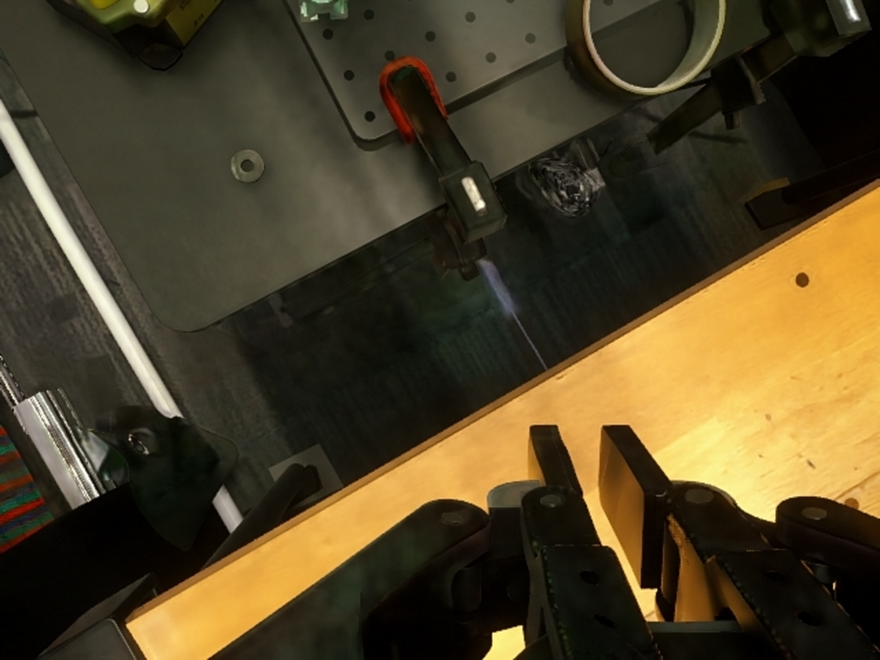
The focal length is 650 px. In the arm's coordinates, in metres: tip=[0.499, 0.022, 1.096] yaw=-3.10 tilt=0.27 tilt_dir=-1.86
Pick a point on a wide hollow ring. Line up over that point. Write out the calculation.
Wide hollow ring: pixel (695, 62)
Going straight down, the gripper lands at: (418, 359)
Gap right in the image ≈ 0.126 m
Gap up in the image ≈ 0.186 m
Image right, in the arm's axes = (cos(yaw), sin(yaw)) = (cos(-3.10), sin(-3.10)) = (-0.999, -0.042)
Image up, in the arm's axes = (-sin(yaw), cos(yaw)) = (0.042, -0.999)
Move = gap right × image right + gap up × image up = 0.126 × (-0.999, -0.042) + 0.186 × (0.042, -0.999) = (-0.118, -0.191) m
Target = tip + move = (0.499, 0.022) + (-0.118, -0.191) = (0.381, -0.169) m
Distance to move = √((-0.118)² + (-0.191)²) = 0.225 m
Already lined up (within 0.02 m)? 0.225 ≥ 0.02, so no
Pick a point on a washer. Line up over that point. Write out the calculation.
Washer: pixel (235, 168)
Going straight down, the gripper lands at: (418, 359)
Gap right in the image ≈ -0.133 m
Gap up in the image ≈ 0.130 m
Image right, in the arm's axes = (cos(yaw), sin(yaw)) = (cos(-3.10), sin(-3.10)) = (-0.999, -0.042)
Image up, in the arm's axes = (-sin(yaw), cos(yaw)) = (0.042, -0.999)
Move = gap right × image right + gap up × image up = -0.133 × (-0.999, -0.042) + 0.130 × (0.042, -0.999) = (0.138, -0.124) m
Target = tip + move = (0.499, 0.022) + (0.138, -0.124) = (0.637, -0.102) m
Distance to move = √(0.138² + (-0.124)²) = 0.186 m
Already lined up (within 0.02 m)? 0.186 ≥ 0.02, so no
